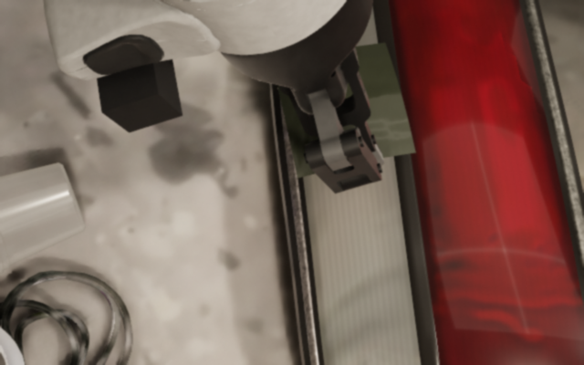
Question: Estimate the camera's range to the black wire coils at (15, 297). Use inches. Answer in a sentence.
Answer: The camera sees the black wire coils at (15, 297) at a depth of 23.1 inches.

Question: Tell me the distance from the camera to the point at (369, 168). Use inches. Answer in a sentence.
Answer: The distance between the lens and the point at (369, 168) is 16.7 inches.

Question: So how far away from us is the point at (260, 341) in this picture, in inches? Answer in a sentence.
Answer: The depth of the point at (260, 341) is 23.9 inches.

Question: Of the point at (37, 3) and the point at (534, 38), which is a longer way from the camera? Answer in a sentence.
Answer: Between the point at (37, 3) and the point at (534, 38), the more distant from the lens is the point at (37, 3).

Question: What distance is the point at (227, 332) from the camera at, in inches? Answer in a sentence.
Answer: The picture puts the point at (227, 332) at a depth of 24.0 inches.

